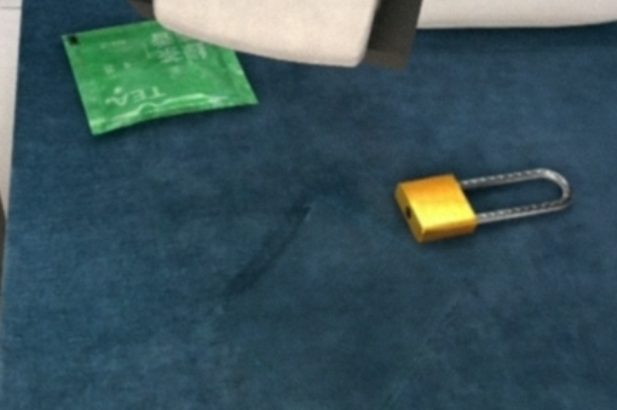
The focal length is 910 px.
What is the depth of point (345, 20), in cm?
25.5
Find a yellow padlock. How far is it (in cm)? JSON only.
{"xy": [423, 214], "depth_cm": 48.2}
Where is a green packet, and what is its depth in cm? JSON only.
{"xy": [163, 60], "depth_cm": 54.7}
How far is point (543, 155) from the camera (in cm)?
53.2
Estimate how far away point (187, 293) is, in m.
0.458
